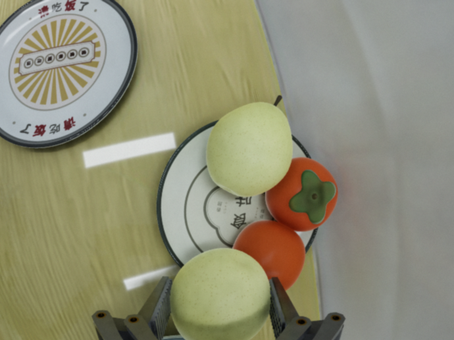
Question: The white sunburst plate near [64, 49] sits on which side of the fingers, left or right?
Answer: left

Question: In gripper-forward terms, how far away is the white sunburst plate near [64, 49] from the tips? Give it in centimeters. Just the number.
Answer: 4.8

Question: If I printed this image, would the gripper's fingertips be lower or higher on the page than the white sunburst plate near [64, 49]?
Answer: lower

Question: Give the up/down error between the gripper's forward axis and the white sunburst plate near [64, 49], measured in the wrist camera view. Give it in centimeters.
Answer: 21.4 up

